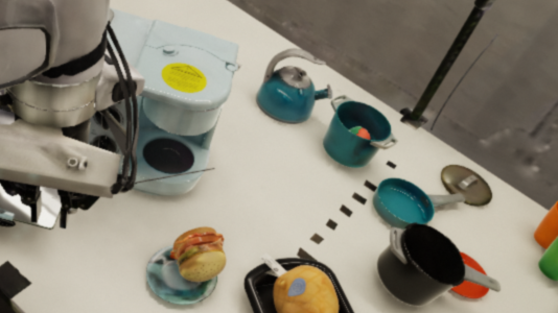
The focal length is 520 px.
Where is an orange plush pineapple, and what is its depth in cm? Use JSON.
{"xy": [299, 287], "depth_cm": 70.7}
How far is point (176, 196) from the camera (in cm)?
85.8
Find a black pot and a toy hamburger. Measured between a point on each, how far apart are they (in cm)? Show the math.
Black pot: pixel (411, 268), depth ≈ 76.8 cm
Toy hamburger: pixel (191, 251), depth ≈ 71.1 cm
Gap in the image plane ≈ 32.5 cm
Depth gap = 76.8 - 71.1 = 5.7 cm
Total distance = √(gap in the image plane² + depth gap²) = √(32.5² + 5.7²) = 33.0 cm
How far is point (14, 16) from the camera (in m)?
0.351
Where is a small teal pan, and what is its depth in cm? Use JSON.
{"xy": [415, 206], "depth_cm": 98.4}
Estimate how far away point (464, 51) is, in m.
1.298
